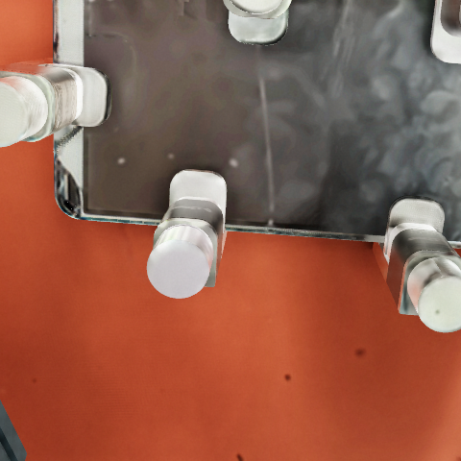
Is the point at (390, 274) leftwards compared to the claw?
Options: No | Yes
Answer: No
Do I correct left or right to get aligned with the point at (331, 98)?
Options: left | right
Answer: right
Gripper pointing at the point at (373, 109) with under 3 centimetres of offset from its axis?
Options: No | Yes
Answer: No
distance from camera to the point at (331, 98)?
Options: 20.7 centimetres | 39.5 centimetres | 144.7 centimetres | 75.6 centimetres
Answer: 20.7 centimetres
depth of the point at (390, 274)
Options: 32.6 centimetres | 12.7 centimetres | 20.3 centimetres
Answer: 20.3 centimetres
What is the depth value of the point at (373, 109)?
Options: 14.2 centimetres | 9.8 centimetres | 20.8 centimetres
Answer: 20.8 centimetres
